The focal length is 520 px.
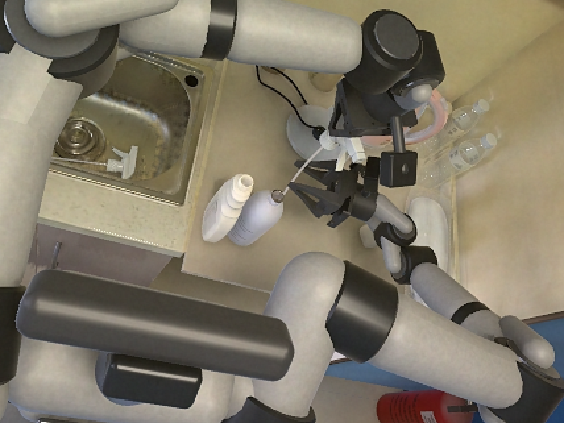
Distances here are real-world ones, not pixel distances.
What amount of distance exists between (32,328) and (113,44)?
0.20m

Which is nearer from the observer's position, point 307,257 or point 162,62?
point 307,257

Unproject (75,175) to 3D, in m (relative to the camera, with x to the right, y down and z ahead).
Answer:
(-0.387, -0.068, 0.972)

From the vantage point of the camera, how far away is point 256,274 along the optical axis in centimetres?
104.7

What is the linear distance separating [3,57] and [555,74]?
1.08m

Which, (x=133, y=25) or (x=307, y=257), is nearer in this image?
(x=133, y=25)

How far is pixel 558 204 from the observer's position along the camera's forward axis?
3.232ft

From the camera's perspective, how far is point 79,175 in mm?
975

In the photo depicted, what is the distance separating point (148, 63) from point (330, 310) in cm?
84.1

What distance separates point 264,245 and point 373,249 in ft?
0.88

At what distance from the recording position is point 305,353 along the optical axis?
0.50 metres

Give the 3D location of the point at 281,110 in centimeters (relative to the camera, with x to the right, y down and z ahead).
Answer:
(-0.2, -24.3, 121.6)

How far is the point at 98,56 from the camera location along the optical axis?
1.210ft

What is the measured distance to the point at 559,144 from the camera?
3.337 ft

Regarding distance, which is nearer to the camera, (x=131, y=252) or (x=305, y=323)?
(x=305, y=323)

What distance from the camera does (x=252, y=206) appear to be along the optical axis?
0.93 meters

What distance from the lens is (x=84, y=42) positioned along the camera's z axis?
0.36 meters
